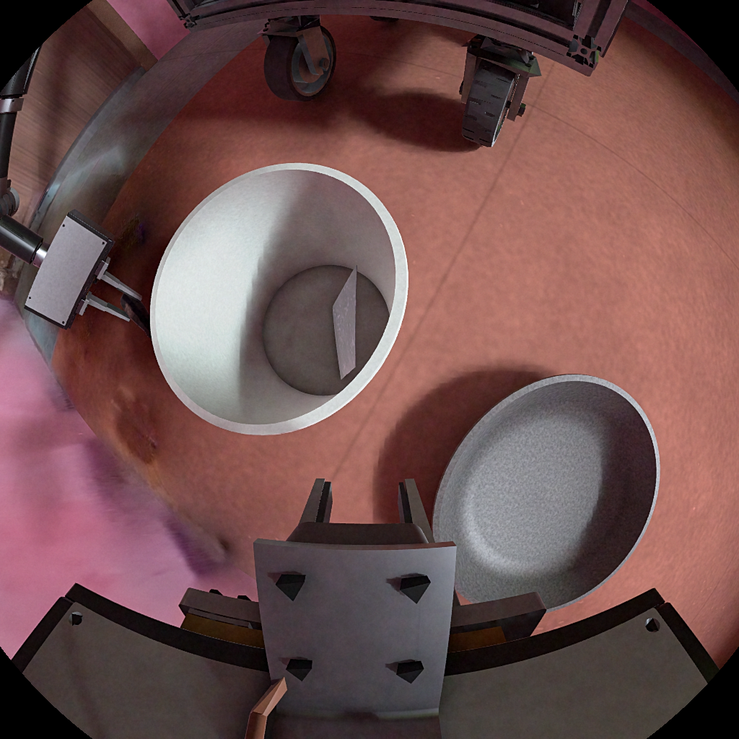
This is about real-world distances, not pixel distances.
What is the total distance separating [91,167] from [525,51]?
102.4cm

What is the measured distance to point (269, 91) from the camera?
441mm

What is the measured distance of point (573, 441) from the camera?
34.9 cm

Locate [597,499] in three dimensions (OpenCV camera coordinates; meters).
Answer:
(0.318, 0.182, 0.338)

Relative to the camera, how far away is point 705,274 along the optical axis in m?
0.324

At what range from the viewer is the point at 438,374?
379 millimetres

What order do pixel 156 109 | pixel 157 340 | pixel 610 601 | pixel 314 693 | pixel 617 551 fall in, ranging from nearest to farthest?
pixel 314 693 < pixel 157 340 < pixel 617 551 < pixel 610 601 < pixel 156 109

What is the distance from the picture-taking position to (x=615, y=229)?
0.354 meters

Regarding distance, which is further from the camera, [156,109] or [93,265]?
[156,109]

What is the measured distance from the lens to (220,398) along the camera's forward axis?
24.5 centimetres

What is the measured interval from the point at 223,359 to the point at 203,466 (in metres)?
0.211

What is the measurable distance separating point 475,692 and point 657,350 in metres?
0.519

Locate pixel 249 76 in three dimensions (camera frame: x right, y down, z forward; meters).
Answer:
(-0.264, -0.644, 0.453)

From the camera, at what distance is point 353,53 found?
42.5 cm

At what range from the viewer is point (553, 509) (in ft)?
1.138

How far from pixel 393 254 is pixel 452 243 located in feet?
0.738

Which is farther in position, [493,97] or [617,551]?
[617,551]
